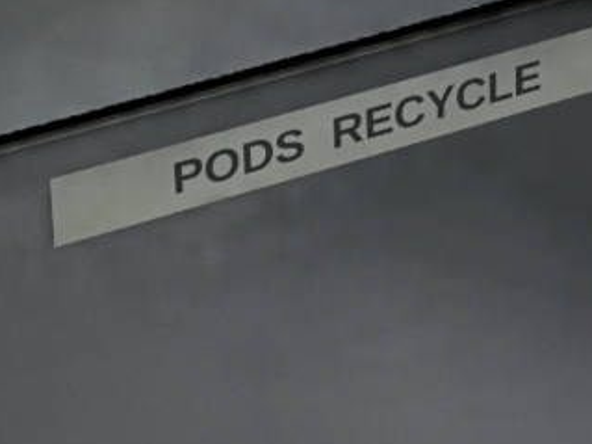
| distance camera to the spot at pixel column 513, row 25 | 61.3cm |
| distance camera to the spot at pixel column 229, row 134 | 58.8cm |
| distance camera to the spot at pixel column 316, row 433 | 62.2cm |
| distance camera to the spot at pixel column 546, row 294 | 64.0cm |
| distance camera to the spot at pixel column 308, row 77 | 59.3cm |
